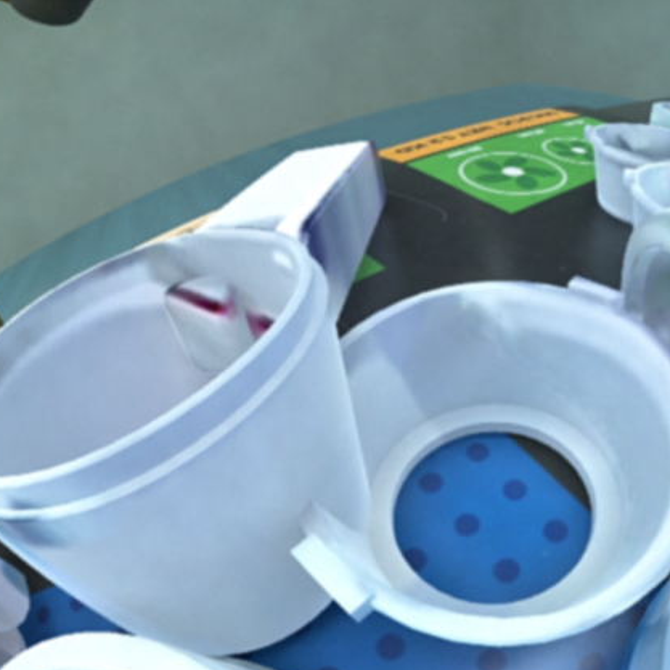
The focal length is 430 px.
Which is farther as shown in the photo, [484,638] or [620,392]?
[620,392]

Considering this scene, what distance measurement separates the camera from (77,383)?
0.237 feet

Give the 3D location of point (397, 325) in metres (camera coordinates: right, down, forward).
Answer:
(0.010, -0.002, 0.068)

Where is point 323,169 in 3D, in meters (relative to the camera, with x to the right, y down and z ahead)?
(-0.004, -0.050, 0.123)

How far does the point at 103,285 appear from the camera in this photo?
0.07 m

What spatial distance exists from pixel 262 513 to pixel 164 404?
0.192 feet

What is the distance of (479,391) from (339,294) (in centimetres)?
4.2

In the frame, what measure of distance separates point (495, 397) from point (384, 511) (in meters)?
0.03

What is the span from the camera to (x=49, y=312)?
66mm

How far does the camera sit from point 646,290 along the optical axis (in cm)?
7.0

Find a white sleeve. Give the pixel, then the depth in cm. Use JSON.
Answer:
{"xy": [624, 416], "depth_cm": 5.6}

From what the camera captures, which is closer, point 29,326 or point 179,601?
point 179,601

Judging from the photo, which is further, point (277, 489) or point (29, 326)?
point (29, 326)

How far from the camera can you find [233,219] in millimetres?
101

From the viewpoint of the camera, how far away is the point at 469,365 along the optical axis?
0.07m

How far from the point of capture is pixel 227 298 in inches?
2.90

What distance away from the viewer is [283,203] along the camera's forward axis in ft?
0.33
